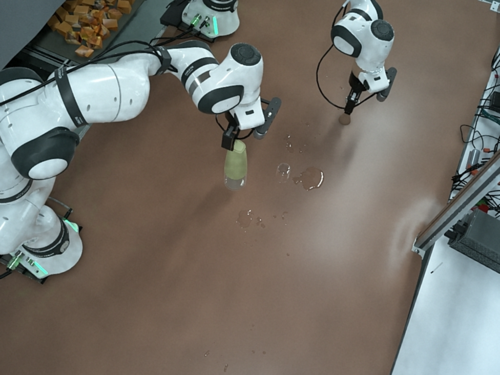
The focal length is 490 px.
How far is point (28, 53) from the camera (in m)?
2.589
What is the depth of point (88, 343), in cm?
136.1
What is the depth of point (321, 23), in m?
1.965
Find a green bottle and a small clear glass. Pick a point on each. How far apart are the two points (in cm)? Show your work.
Green bottle: pixel (237, 168), depth ≈ 147.0 cm
Small clear glass: pixel (281, 172), depth ≈ 157.4 cm
Offset in the image plane ≈ 14.0 cm
Depth offset = 157.4 - 147.0 = 10.4 cm
Straight-line distance = sqrt(offset in the image plane^2 + depth offset^2) = sqrt(14.0^2 + 10.4^2) = 17.4 cm
